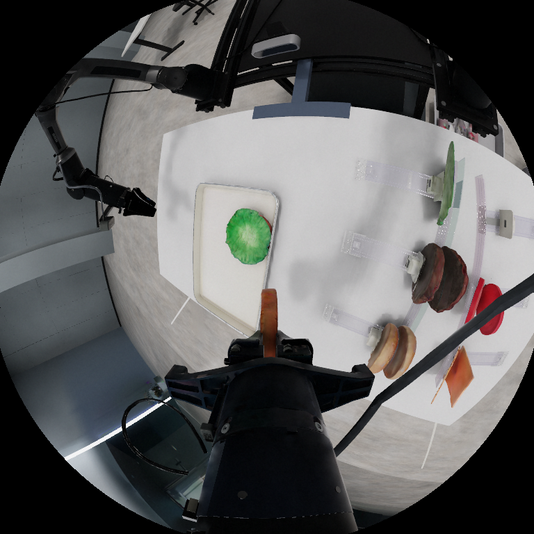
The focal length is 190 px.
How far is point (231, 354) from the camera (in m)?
0.111
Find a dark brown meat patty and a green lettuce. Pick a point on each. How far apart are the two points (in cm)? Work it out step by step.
Dark brown meat patty: at (430, 274), depth ≈ 17.4 cm
Green lettuce: at (252, 240), depth ≈ 39.3 cm
Difference in the image plane ≈ 23.9 cm
Depth difference = 39.3 - 17.4 = 21.9 cm
Total distance = √(difference in the image plane² + depth difference²) = √(23.9² + 21.9²) = 32.4 cm
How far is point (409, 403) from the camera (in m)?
0.290
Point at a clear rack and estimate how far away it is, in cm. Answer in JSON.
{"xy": [480, 240], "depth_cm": 15.7}
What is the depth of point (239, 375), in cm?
10.0
